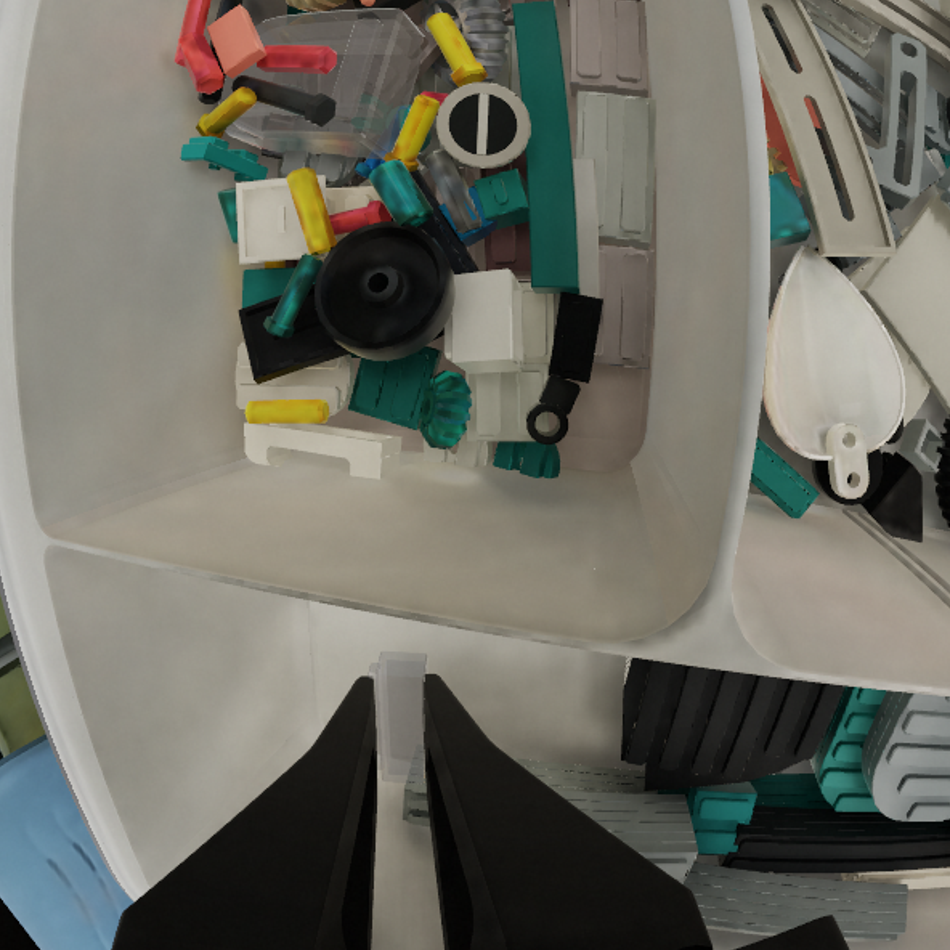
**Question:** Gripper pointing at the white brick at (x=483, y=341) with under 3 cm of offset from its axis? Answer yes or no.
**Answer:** no

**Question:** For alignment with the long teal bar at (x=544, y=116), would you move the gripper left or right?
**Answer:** The lateral correction needed for the long teal bar at (x=544, y=116) is to the right.

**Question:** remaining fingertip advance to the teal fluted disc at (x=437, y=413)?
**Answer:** Moving straight along its axis, the tool tip reaches the level of the teal fluted disc at (x=437, y=413) after 0.013 m.

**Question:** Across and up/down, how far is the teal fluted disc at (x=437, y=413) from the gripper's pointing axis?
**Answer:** To center the teal fluted disc at (x=437, y=413) on the tool axis, the gripper moves 0.007 m right and 0.056 m up.

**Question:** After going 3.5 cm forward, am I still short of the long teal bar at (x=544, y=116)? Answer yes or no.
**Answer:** no

